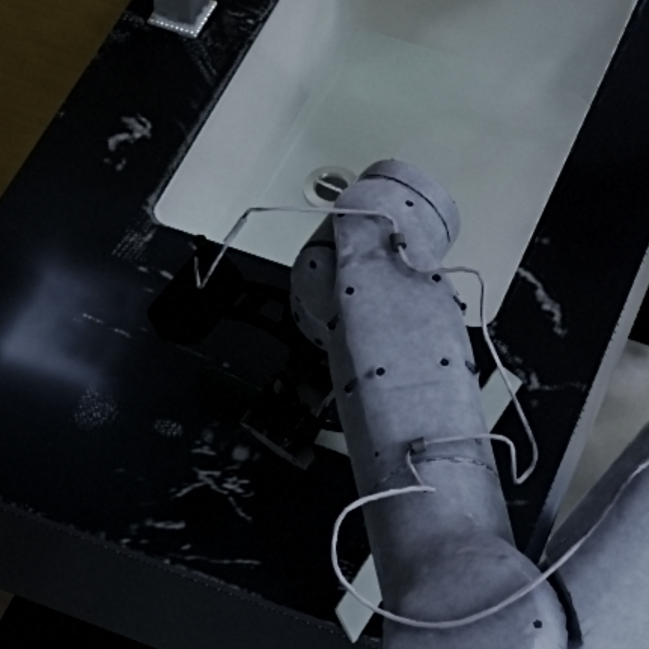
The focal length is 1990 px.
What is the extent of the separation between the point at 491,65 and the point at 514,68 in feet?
0.07

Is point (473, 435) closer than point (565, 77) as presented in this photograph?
Yes

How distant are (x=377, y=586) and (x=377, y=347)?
303 millimetres

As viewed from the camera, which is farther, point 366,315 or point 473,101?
point 473,101

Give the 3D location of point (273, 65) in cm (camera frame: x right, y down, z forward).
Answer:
(-4.7, -23.6, 181.9)

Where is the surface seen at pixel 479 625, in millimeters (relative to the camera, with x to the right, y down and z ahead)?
(81, 157, 1030)

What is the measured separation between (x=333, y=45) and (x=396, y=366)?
849 mm

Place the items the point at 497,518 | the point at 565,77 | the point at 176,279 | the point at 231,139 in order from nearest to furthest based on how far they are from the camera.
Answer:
the point at 497,518
the point at 176,279
the point at 231,139
the point at 565,77

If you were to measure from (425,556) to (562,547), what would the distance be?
7.8 centimetres

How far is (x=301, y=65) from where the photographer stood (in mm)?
1895

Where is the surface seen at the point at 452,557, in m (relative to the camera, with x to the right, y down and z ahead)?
(0.069, 0.125, 1.064)

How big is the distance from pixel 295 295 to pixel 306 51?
26.30 inches

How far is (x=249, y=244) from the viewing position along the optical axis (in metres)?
1.82

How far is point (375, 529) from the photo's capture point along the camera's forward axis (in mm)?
1126

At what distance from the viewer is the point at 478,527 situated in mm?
1086

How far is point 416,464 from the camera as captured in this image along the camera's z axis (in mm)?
1125

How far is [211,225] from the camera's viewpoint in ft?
5.83

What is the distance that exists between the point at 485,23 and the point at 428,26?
61mm

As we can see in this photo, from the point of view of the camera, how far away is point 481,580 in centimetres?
104.5

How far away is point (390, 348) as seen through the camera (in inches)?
45.79

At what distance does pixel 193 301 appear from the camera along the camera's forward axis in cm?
138.7

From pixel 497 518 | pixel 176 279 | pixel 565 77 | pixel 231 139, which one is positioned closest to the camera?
pixel 497 518

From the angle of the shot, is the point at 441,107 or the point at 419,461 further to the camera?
the point at 441,107
